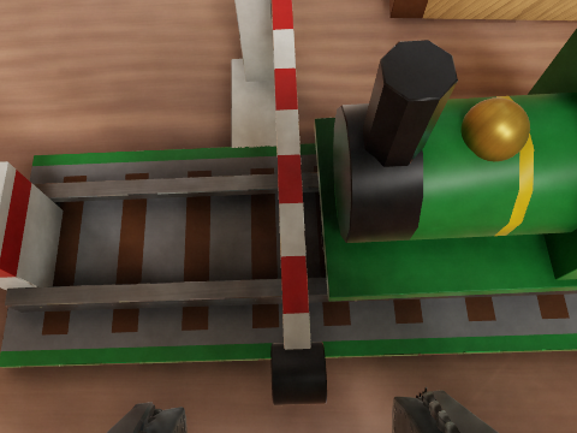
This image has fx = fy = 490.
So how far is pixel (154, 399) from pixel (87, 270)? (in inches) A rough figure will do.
roughly 2 inches

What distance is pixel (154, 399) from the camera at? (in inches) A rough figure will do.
Close to 6 inches.

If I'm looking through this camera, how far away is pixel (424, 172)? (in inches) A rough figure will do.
The depth is 4 inches.

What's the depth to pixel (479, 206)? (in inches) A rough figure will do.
4 inches or so.

